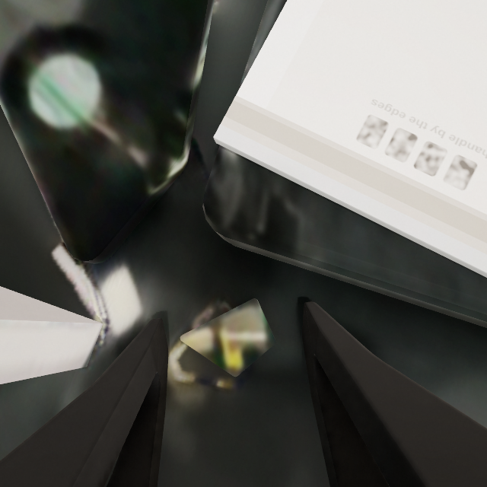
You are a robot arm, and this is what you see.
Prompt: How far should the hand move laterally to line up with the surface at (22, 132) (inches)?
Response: 2.6 in to the left.

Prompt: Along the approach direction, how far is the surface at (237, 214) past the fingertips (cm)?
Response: 1.1 cm.

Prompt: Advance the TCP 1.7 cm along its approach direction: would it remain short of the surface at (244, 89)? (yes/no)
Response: Yes.

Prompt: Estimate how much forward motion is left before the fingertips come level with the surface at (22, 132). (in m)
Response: 0.043 m.

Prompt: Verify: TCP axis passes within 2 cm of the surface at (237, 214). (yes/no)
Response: No.

